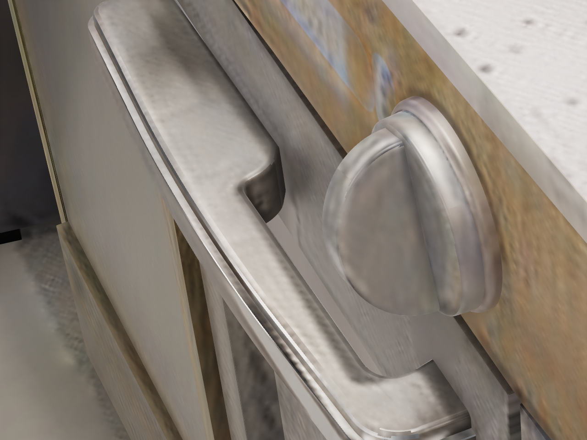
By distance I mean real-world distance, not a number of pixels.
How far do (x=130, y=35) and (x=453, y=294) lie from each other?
235 mm

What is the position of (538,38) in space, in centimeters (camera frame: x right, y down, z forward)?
(5.5, -4.0, 44.7)

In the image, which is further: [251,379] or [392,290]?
[251,379]

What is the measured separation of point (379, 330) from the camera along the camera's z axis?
0.601 meters

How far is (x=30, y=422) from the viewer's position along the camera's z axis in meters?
1.226

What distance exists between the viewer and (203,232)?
0.615 m

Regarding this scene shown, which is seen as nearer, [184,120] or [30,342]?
[184,120]

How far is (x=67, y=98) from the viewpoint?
1.019m

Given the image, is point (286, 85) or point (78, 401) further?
point (78, 401)

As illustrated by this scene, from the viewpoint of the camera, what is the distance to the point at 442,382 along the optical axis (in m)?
0.550

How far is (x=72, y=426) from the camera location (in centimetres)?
121.9

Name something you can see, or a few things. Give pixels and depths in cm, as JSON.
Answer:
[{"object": "panel knob", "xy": [378, 189], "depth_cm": 48.3}]

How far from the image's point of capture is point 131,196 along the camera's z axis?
3.084 ft

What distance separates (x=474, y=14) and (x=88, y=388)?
32.18 inches

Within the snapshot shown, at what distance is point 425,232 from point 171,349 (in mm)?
506

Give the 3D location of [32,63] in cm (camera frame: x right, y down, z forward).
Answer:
(-14.2, -8.5, 109.1)

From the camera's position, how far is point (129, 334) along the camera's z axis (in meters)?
1.098

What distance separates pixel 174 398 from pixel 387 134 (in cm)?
55.8
